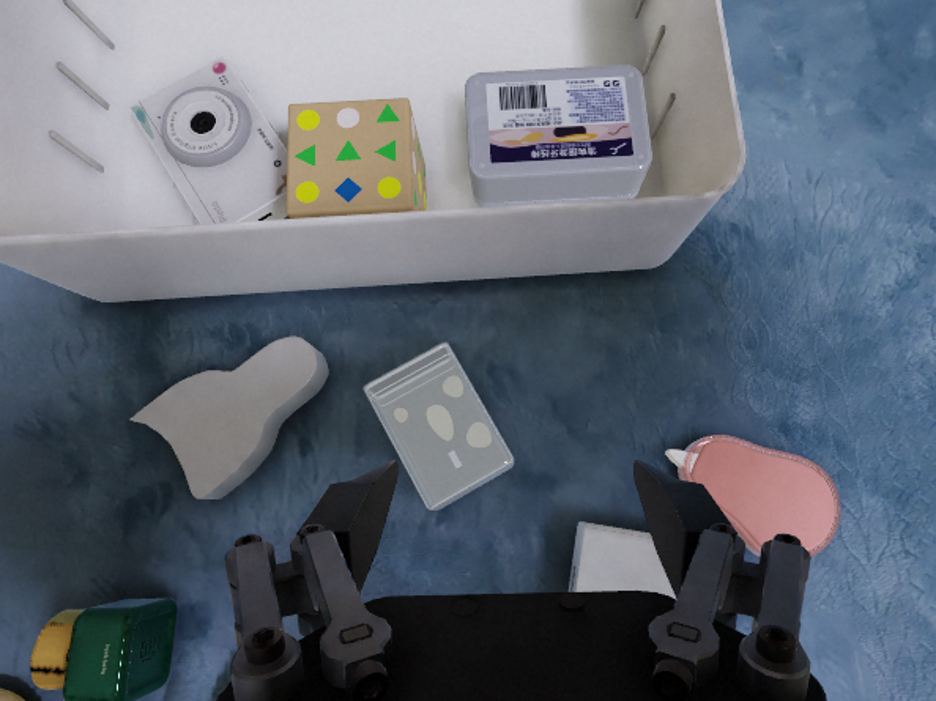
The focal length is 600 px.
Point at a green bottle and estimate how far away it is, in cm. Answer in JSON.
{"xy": [133, 635], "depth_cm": 24.7}
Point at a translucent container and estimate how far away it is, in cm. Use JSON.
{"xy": [445, 440], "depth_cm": 27.0}
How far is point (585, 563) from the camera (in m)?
0.259
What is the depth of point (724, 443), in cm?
28.4
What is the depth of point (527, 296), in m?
0.316
